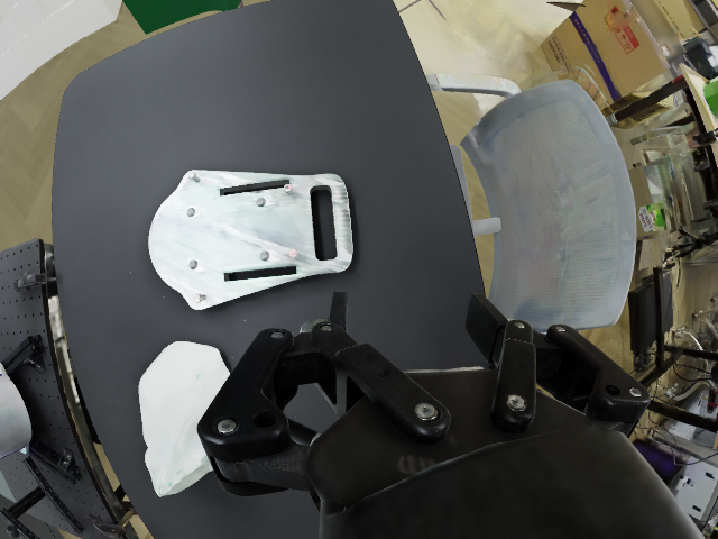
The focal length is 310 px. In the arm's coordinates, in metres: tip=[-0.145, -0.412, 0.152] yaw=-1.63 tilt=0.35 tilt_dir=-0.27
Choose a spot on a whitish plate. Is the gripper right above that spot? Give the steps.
Whitish plate: pixel (190, 253)
Going straight down, the gripper lands at: (360, 288)
Gap right in the image ≈ -0.227 m
Gap up in the image ≈ 0.044 m
Image right, in the arm's axes = (cos(yaw), sin(yaw)) = (cos(-1.63), sin(-1.63)) = (-0.059, -0.998)
Image up, in the arm's axes = (-sin(yaw), cos(yaw)) = (0.998, -0.059)
Move = gap right × image right + gap up × image up = -0.227 × (-0.059, -0.998) + 0.044 × (0.998, -0.059) = (0.057, 0.224) m
Goal = tip + move = (-0.145, -0.412) + (0.057, 0.224) = (-0.088, -0.188) m
Length of the move = √(0.057² + 0.224²) = 0.231 m
Lined up (within 0.02 m)? 0.231 ≥ 0.02, so no
